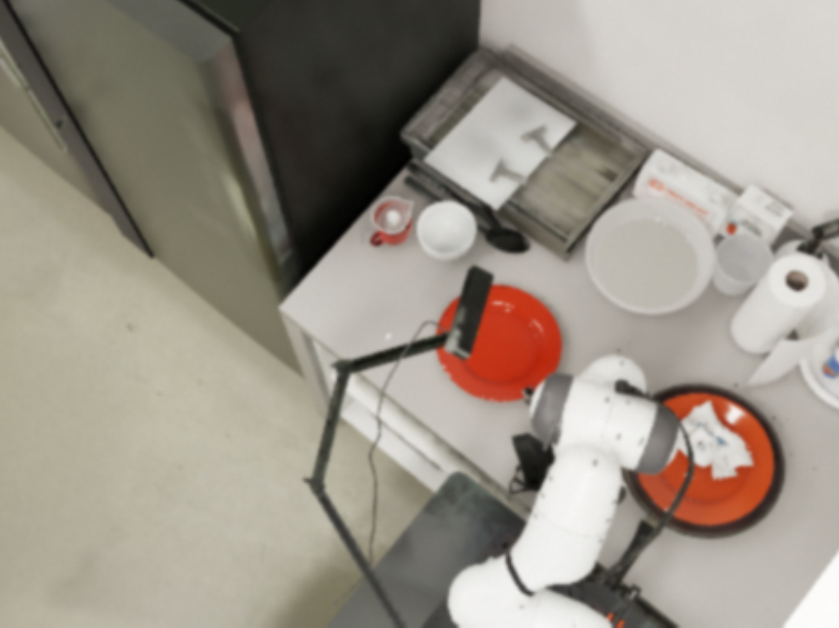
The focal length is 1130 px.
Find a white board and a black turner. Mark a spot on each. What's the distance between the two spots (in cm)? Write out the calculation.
White board: at (488, 121), depth ≈ 256.2 cm
Black turner: at (492, 222), depth ≈ 252.1 cm
Gap across the image ≈ 23.4 cm
Depth gap = 256.2 − 252.1 = 4.1 cm
Total distance = √(gap across the image² + depth gap²) = √(23.4² + 4.1²) = 23.8 cm
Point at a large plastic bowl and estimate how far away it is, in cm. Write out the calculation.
Pixel: (657, 270)
Edges: (586, 255), (715, 255)
Size in pixels = 715 − 586 = 129 px
Actual size ≈ 26.1 cm
Distance from the camera = focal length × actual size ÷ size in pixels = 1130 × 26.1 ÷ 129 = 228.6 cm
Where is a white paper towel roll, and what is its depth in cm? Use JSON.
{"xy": [781, 304], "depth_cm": 211.6}
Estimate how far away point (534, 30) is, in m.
2.485
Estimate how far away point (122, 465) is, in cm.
343.2
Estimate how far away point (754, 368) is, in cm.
234.8
